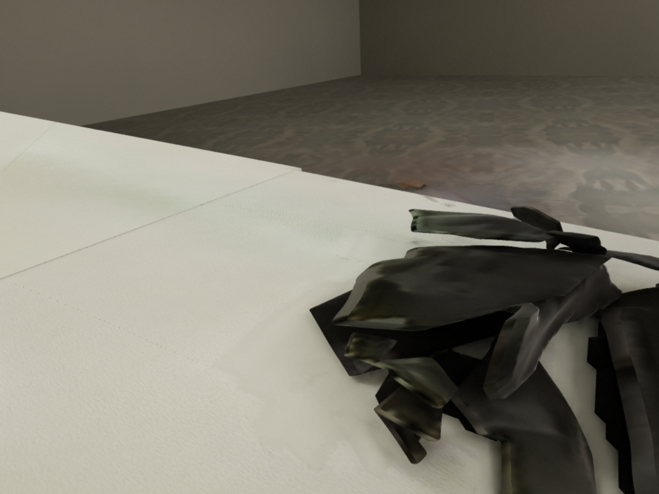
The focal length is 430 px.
- From this vantage point, how far off is pixel (x=103, y=463)? Use inches.
- about 8.3 inches
- Does pixel (x=293, y=266) or pixel (x=83, y=406) sit farther from the camera?
- pixel (x=293, y=266)
- Work out how far pixel (x=54, y=484) is from the camera's viewpoint. Use inches.
- about 8.0 inches
- What depth does the camera see pixel (x=654, y=244) at? Use inches.
- about 14.7 inches
- Would pixel (x=327, y=195) be farther from the viewpoint than pixel (x=210, y=238)? Write 1 for yes and 0 for no.
- 1
- I'd like to know the distance between pixel (x=327, y=195) and pixel (x=83, y=406). Use inches.
- about 14.2 inches
